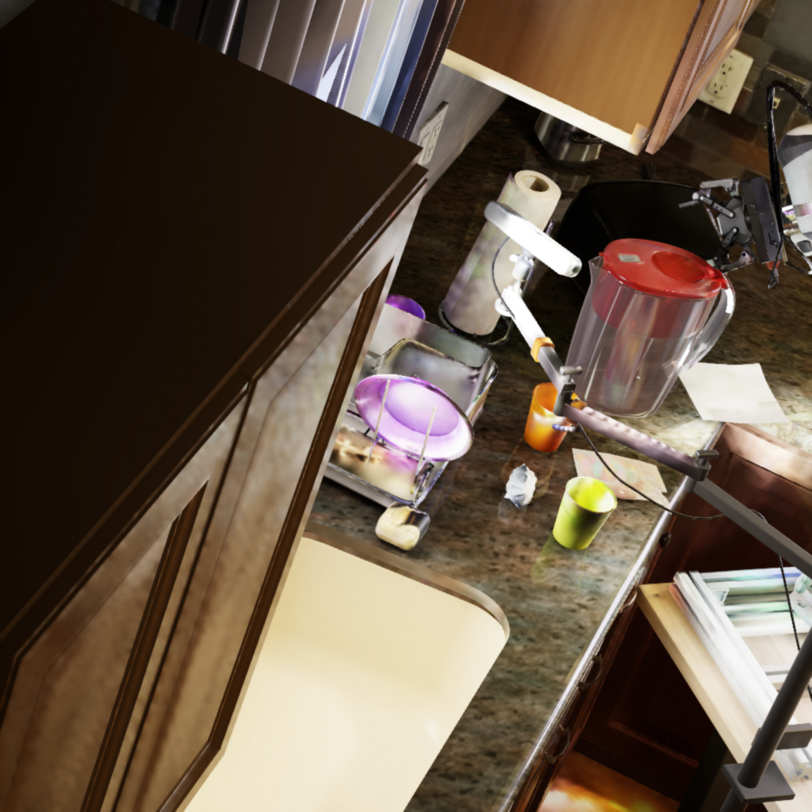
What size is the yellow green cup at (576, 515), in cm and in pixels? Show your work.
Physical size ≈ 11.0 cm
Edge pixels: (557, 541), (601, 482)
Size in the image = sqrt((601 - 557)^2 + (541 - 482)^2) = 74 px
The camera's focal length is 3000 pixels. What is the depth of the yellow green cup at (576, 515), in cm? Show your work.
Distance = focal length * physical size / size in the image = 3000 * 11.0 / 74 = 445.9 cm
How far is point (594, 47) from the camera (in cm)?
435.5
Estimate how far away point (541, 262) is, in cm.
505.9
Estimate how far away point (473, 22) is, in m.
4.408
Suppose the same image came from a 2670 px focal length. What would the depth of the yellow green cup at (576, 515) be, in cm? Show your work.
Distance = focal length * physical size / size in the image = 2670 * 11.0 / 74 = 396.9 cm
